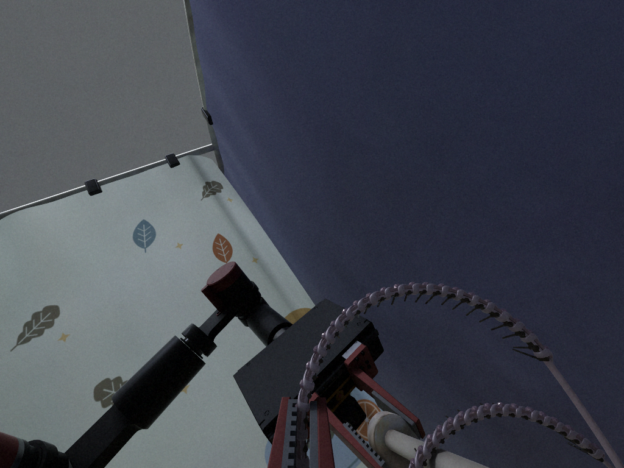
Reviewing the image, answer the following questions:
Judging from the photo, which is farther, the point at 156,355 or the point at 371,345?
the point at 156,355

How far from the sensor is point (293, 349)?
0.284 metres

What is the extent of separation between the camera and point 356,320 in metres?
0.284

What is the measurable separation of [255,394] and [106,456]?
19.7 centimetres

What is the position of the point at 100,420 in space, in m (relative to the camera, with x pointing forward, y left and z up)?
(0.310, 0.253, -0.223)

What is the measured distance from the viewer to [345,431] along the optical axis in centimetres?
19.9

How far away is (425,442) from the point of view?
0.137 m

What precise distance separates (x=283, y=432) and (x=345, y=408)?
18.7cm

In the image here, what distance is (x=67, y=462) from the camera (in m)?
0.272

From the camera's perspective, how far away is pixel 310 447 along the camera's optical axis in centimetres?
9.3

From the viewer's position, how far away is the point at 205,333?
14.65 inches

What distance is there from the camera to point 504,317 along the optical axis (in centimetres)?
12.4

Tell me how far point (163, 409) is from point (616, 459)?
1.309 ft

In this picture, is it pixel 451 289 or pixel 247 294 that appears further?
pixel 247 294

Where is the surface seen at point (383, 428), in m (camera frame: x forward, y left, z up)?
(0.185, -0.051, -0.138)

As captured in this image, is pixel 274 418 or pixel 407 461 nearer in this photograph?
pixel 407 461

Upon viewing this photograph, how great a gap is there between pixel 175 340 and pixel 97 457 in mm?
128
